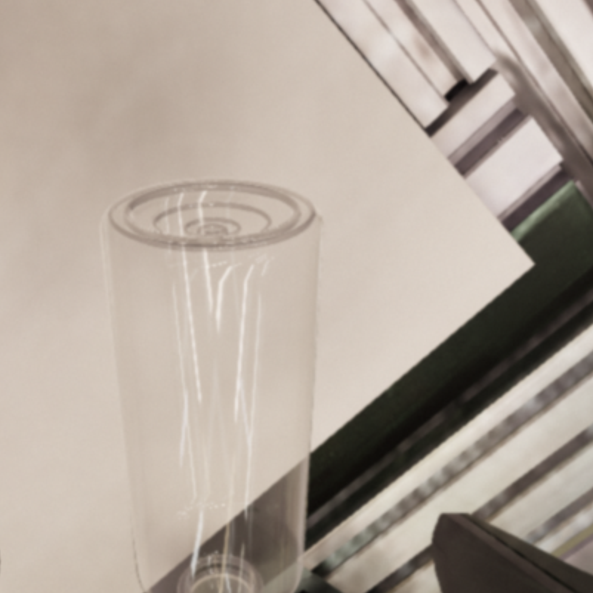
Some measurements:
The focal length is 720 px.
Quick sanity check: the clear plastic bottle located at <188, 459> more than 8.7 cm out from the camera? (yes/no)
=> yes
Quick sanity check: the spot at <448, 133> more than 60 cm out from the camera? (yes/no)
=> no
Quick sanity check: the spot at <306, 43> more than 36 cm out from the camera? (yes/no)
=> no
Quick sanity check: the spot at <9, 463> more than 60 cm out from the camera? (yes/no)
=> no
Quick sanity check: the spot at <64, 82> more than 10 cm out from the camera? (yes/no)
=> yes
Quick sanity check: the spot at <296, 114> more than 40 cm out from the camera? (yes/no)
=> no
